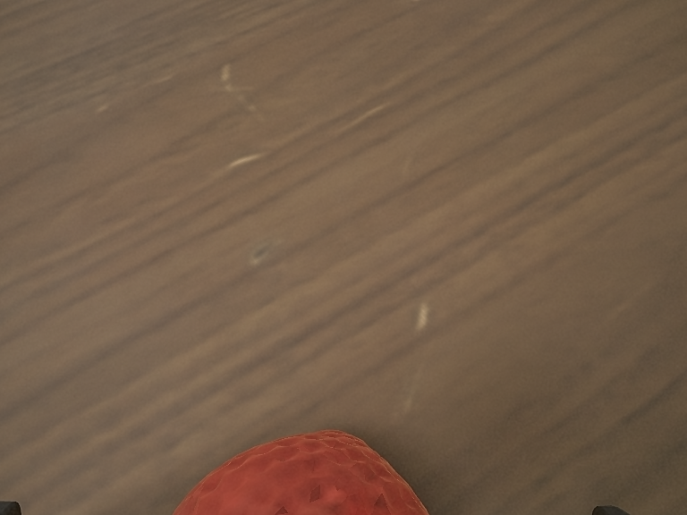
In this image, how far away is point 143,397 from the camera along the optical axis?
161 millimetres

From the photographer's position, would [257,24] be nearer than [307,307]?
No

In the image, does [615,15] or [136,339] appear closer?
[136,339]

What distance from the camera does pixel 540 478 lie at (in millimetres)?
157

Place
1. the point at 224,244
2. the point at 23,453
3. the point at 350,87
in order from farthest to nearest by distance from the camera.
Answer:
the point at 350,87
the point at 224,244
the point at 23,453

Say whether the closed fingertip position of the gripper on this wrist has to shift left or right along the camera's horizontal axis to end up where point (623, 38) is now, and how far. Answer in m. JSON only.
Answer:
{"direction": "right", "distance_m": 0.074}

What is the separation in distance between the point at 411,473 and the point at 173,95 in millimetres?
102

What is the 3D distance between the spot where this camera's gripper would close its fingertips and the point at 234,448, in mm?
46

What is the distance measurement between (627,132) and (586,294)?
0.045 metres

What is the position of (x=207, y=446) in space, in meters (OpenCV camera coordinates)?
(-0.025, 0.035, 0.157)

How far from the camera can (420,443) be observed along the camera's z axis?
0.521 feet

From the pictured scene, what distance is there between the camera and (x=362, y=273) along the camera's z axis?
17.6 cm

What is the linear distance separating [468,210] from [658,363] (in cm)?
4.9

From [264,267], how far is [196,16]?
0.242ft

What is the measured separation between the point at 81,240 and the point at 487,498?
9.6 centimetres

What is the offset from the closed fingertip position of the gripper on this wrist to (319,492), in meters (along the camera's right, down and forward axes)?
(0.002, -0.006, 0.000)

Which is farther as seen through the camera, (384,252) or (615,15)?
(615,15)

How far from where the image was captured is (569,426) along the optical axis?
0.531 ft

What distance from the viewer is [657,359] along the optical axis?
0.557 ft

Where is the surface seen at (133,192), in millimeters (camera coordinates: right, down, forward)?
(-45, -14, 184)

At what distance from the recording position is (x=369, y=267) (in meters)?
0.177

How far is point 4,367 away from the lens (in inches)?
6.39

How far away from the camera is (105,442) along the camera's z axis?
15.6cm

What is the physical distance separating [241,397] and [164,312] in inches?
0.94

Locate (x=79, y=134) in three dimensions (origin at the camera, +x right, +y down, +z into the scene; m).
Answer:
(-0.059, -0.028, 0.191)

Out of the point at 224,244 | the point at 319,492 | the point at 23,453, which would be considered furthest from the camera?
the point at 224,244
